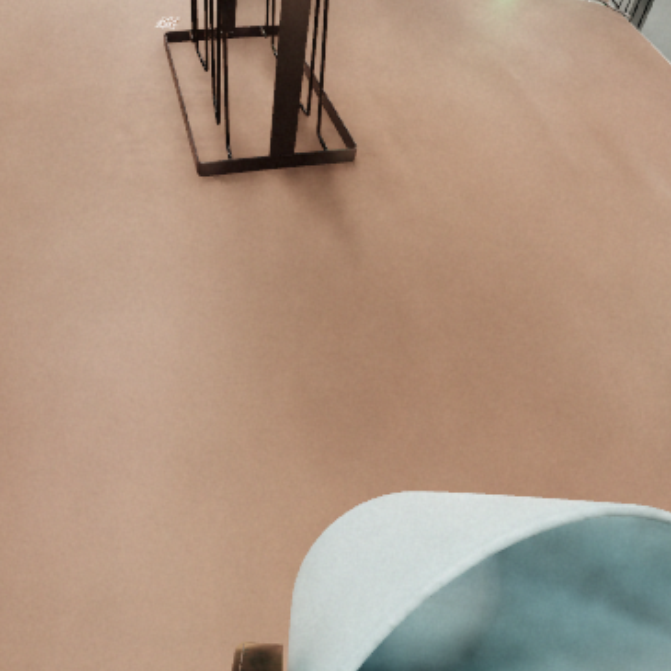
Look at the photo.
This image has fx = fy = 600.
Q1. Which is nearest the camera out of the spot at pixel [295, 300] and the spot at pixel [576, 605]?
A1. the spot at pixel [576, 605]

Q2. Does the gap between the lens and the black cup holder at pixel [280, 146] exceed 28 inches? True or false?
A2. false

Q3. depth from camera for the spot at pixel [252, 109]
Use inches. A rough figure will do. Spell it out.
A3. twenty inches

